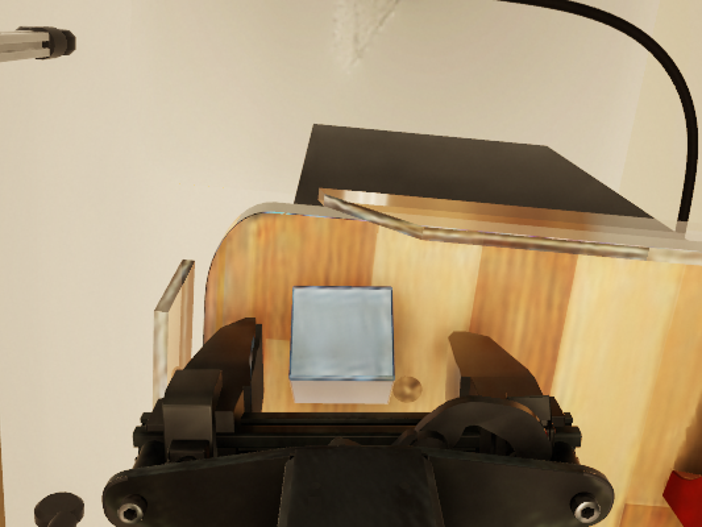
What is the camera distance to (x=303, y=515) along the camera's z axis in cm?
12.6

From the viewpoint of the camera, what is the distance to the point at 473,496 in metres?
0.148

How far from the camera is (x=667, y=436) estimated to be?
0.235m

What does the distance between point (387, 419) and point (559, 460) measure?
3.8 cm

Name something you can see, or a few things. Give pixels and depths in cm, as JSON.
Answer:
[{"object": "blue block", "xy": [361, 341], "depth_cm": 20.9}]

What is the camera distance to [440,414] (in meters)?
0.152

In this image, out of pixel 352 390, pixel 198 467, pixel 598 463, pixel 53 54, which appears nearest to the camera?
pixel 198 467

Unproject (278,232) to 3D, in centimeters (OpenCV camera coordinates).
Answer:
(-2.1, -0.9, 21.2)

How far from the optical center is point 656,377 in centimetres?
22.8

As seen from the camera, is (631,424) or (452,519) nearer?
(452,519)

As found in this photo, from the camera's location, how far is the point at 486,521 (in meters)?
0.150

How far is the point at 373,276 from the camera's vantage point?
0.711 ft

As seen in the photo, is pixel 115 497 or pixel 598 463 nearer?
pixel 115 497

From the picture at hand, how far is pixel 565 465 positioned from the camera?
0.486 ft

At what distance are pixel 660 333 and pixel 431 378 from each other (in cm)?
7.0

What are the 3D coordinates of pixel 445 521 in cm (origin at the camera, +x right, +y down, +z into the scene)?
(1.9, 5.2, 15.0)

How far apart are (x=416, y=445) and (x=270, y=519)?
3.3 cm

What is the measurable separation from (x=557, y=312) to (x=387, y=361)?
5.5cm
